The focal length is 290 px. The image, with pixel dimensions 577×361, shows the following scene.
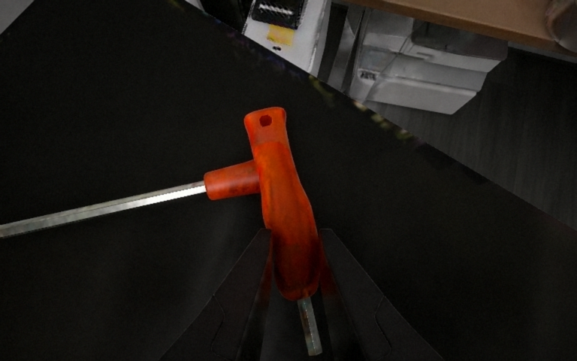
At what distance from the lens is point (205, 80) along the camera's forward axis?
16.4cm

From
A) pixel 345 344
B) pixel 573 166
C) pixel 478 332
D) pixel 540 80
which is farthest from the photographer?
pixel 540 80

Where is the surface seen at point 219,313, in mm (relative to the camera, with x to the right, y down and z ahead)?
(-16, 31, 69)

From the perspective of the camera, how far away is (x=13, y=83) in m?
0.17

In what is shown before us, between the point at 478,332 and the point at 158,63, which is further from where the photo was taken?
the point at 158,63

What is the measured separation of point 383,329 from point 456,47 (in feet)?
3.54

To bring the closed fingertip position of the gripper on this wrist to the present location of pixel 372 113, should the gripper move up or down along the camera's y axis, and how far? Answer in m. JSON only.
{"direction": "up", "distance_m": 0.058}

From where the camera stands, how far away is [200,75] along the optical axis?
164 millimetres

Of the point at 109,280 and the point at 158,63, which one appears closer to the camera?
the point at 109,280

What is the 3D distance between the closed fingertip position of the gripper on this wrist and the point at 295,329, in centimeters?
5.4

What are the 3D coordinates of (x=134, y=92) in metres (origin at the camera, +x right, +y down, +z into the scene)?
(-0.086, -0.049, 0.163)

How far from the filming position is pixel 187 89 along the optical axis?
163 mm

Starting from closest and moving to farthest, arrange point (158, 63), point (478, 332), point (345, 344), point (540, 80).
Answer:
point (345, 344), point (478, 332), point (158, 63), point (540, 80)

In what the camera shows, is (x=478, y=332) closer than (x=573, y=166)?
Yes

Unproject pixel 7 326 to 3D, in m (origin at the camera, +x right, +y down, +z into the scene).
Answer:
(-0.131, 0.068, 0.138)

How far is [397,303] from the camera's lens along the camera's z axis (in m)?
0.14

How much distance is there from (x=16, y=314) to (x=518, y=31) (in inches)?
25.36

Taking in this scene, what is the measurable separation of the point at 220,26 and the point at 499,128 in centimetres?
134.7

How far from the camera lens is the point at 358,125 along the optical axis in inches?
6.17

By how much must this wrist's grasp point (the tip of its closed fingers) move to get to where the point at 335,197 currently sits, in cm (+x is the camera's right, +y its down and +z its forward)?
(2.3, -1.3, 4.0)

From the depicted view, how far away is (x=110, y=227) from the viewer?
147mm

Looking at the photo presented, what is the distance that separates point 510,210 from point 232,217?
0.14 metres

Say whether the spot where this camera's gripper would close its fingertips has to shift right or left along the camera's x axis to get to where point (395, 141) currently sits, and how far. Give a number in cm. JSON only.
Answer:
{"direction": "right", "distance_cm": 5.5}

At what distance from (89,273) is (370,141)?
15.5 cm

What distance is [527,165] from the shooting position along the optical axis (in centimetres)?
114.5

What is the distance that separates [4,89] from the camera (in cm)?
16.4

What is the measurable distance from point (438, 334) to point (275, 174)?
106 mm
